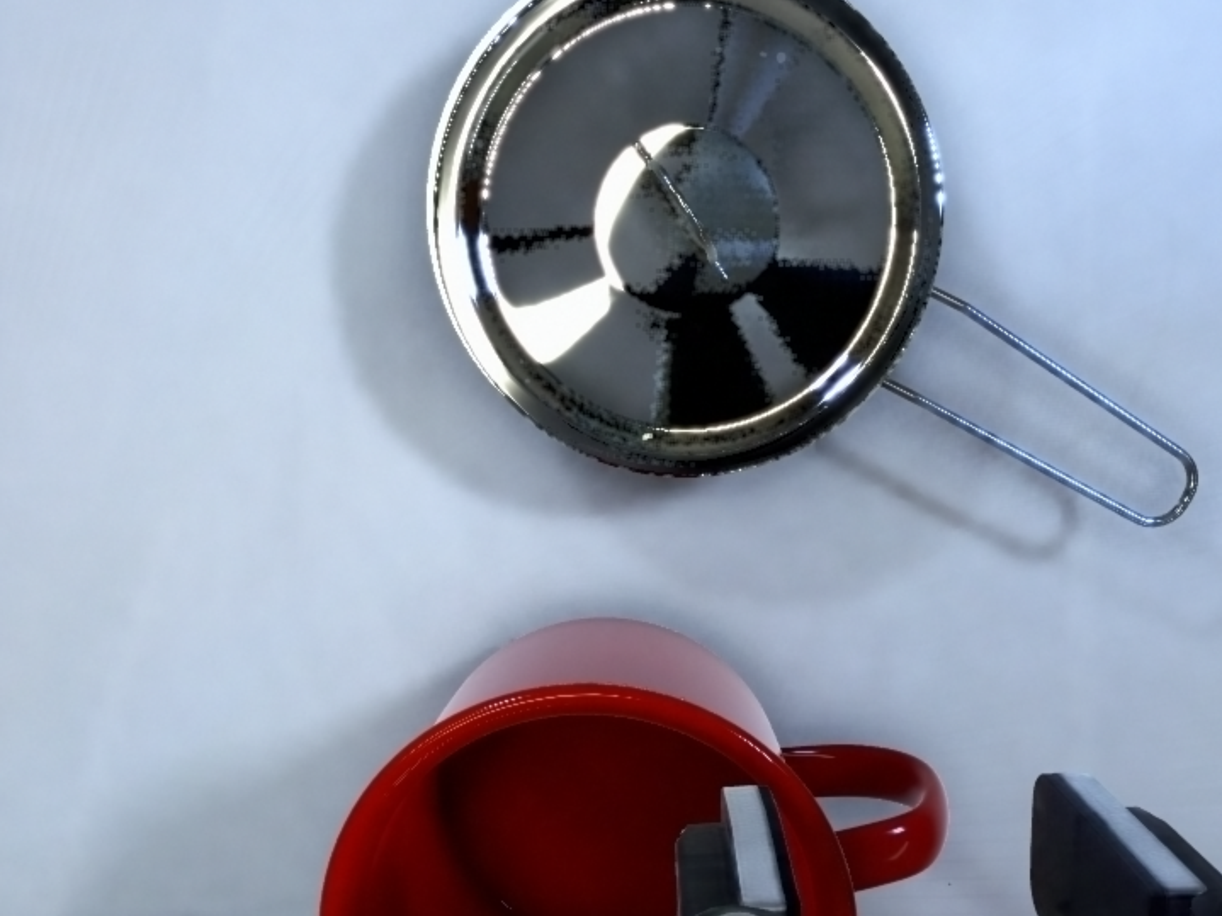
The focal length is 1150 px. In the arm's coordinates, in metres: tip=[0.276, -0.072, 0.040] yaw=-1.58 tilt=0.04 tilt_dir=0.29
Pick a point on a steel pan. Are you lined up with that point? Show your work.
Steel pan: pixel (1074, 383)
Going straight down, the gripper lands at: (802, 656)
Gap right in the image ≈ 0.051 m
Gap up in the image ≈ 0.061 m
Image right, in the arm's axes = (cos(yaw), sin(yaw)) = (cos(-1.58), sin(-1.58)) = (-0.009, -1.000)
Image up, in the arm's axes = (-sin(yaw), cos(yaw)) = (1.000, -0.009)
Move = gap right × image right + gap up × image up = 0.051 × (-0.009, -1.000) + 0.061 × (1.000, -0.009) = (0.061, -0.052) m
New position = tip + move = (0.276, -0.072) + (0.061, -0.052) = (0.337, -0.124) m
Distance to move = √(0.061² + (-0.052)²) = 0.080 m
Lined up (within 0.02 m)? 0.080 ≥ 0.02, so no
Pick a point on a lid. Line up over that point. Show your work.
Lid: pixel (758, 199)
Going straight down, the gripper lands at: (802, 656)
Gap right in the image ≈ -0.012 m
Gap up in the image ≈ 0.098 m
Image right, in the arm's axes = (cos(yaw), sin(yaw)) = (cos(-1.58), sin(-1.58)) = (-0.009, -1.000)
Image up, in the arm's axes = (-sin(yaw), cos(yaw)) = (1.000, -0.009)
Move = gap right × image right + gap up × image up = -0.012 × (-0.009, -1.000) + 0.098 × (1.000, -0.009) = (0.098, 0.011) m
New position = tip + move = (0.276, -0.072) + (0.098, 0.011) = (0.374, -0.061) m
Distance to move = √(0.098² + 0.011²) = 0.099 m
Lined up already (within 0.02 m)? 0.099 ≥ 0.02, so no
